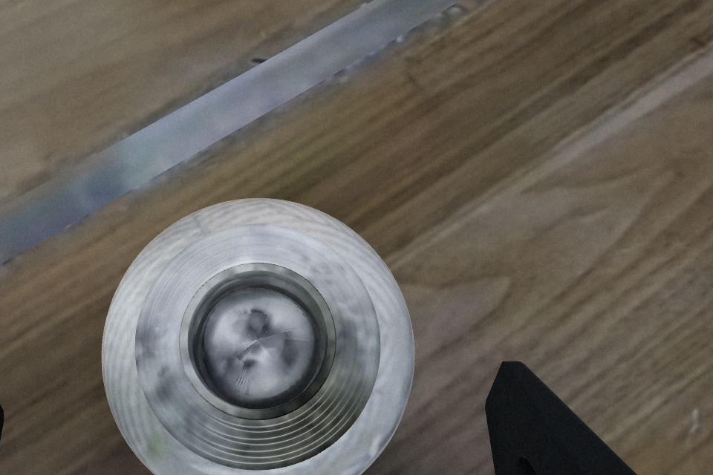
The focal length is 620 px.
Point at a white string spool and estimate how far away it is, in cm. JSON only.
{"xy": [209, 335], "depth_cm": 9.4}
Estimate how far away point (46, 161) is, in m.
0.212
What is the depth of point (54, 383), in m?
0.190
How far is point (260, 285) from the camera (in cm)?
10.1
